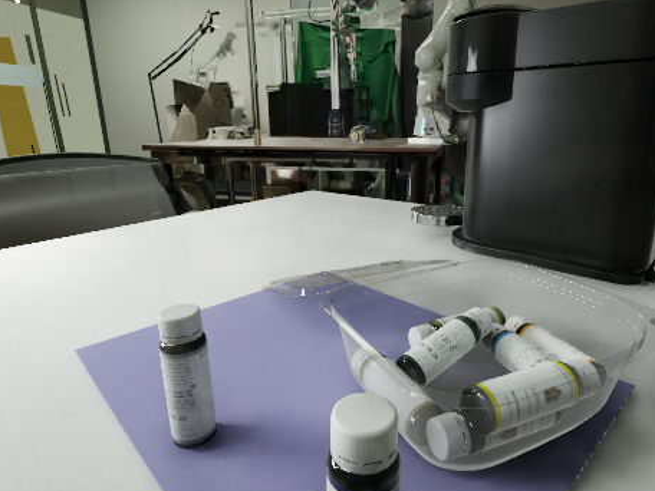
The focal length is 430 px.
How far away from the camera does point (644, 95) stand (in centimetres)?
40.0

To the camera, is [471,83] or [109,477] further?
[471,83]

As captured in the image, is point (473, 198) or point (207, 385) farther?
point (473, 198)

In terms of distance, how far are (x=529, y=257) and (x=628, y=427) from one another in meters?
0.29

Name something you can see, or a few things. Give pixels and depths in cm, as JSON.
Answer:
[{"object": "black coffee machine", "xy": [601, 94], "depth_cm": 42.7}, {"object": "white bottle", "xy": [424, 363], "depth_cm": 27.0}]

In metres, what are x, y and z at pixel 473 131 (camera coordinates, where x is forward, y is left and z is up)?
(0.551, -0.195, 0.153)

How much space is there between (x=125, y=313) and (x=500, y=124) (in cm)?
46.9

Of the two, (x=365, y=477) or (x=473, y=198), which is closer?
(x=365, y=477)

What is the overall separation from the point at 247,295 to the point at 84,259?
11.10 inches

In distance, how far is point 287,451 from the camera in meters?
0.24

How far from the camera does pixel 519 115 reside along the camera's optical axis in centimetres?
49.4

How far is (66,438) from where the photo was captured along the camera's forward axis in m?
0.26

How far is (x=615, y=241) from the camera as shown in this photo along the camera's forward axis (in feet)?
1.47

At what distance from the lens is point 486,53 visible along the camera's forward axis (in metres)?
0.49

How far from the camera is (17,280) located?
20.71 inches

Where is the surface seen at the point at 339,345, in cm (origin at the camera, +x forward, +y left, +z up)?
(34.6, -1.1, -8.0)

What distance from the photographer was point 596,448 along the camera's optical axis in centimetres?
22.8

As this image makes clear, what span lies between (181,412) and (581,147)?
0.46 m
